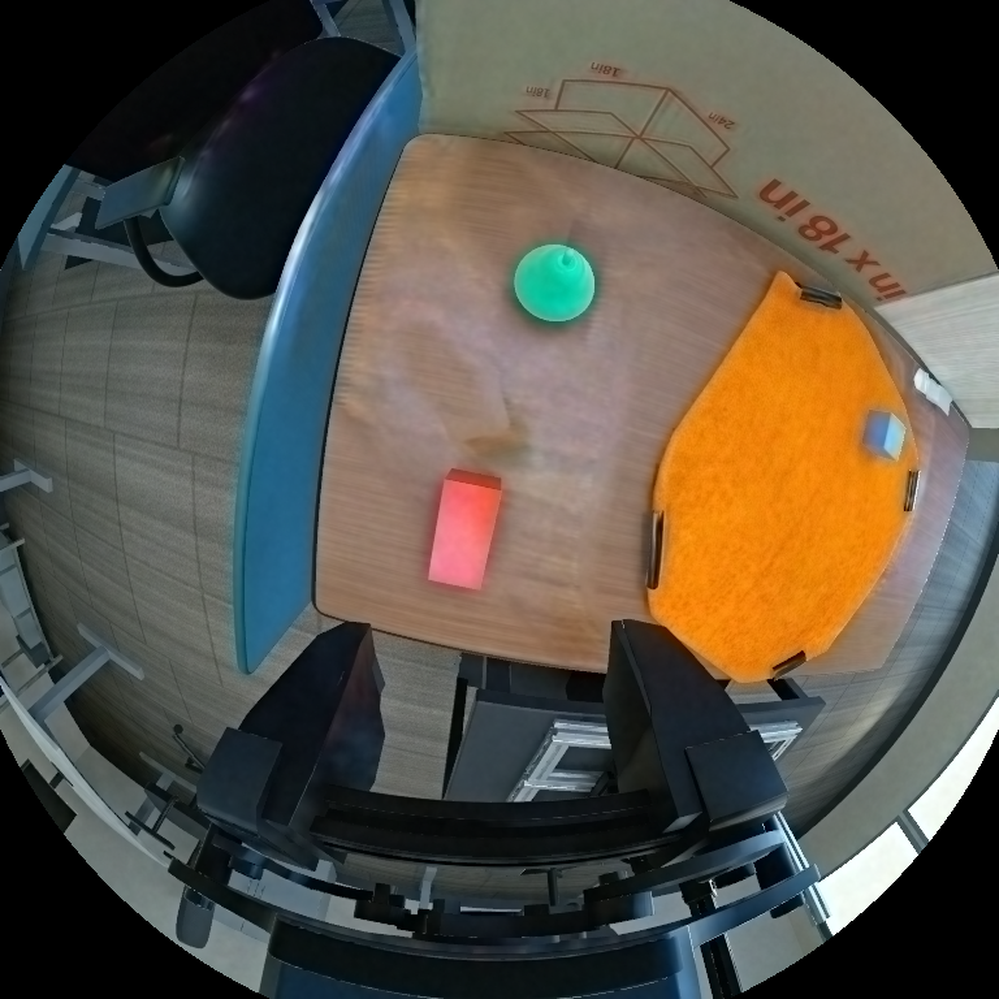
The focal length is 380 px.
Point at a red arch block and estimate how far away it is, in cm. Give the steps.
Location: (470, 515)
Opposite edges: (453, 585), (475, 473)
Apparent size = √((475 - 453)² + (585 - 473)²) = 114 px
True size ≈ 6.2 cm
Distance from the camera = focal length · true size / apparent size = 380 · 6.2 / 114 = 20.7 cm
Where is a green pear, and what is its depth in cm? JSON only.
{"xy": [558, 269], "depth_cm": 13.9}
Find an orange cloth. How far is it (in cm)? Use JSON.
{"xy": [826, 528], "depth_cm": 22.4}
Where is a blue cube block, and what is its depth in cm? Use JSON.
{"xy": [885, 436], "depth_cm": 17.8}
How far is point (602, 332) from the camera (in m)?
0.19
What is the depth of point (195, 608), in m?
1.06
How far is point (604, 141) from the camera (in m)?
0.14
